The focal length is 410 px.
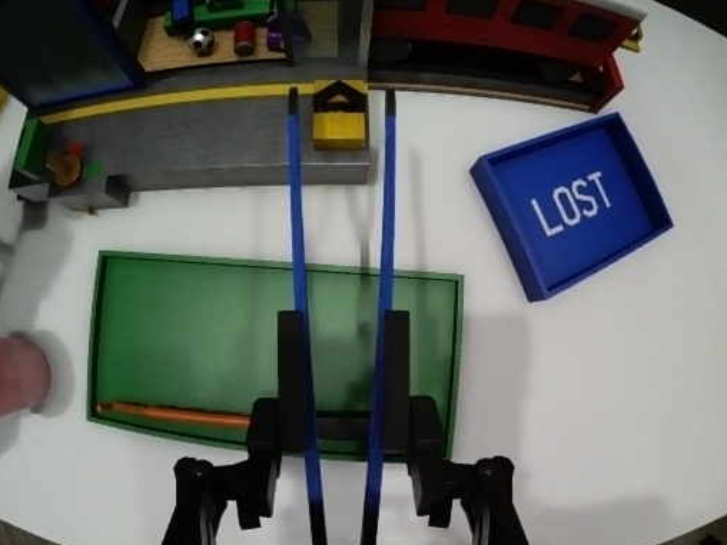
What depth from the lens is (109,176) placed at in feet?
0.76

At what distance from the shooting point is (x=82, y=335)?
248 millimetres

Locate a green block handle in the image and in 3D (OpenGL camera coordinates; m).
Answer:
(42,139), at (-0.197, 0.083, -0.186)

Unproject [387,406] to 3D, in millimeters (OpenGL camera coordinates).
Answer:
(7, -39, -115)

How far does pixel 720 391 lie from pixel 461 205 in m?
0.32

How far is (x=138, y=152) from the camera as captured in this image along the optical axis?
0.766 feet

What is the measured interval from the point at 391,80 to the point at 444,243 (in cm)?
12.9

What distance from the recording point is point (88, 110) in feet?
0.78

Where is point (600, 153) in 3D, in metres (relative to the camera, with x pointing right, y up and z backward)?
(0.198, 0.098, -0.290)

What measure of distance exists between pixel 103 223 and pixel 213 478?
25.0 centimetres

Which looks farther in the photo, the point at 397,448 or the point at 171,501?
the point at 171,501

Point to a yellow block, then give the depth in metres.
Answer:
(341, 107), 0.227 metres

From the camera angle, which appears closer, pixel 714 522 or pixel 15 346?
pixel 15 346

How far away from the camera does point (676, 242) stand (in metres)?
0.29

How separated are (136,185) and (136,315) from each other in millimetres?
92

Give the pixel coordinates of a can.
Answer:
(239, 40)

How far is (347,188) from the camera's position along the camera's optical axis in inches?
10.86

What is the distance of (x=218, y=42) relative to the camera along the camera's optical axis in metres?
0.28

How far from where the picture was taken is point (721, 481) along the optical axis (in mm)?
260
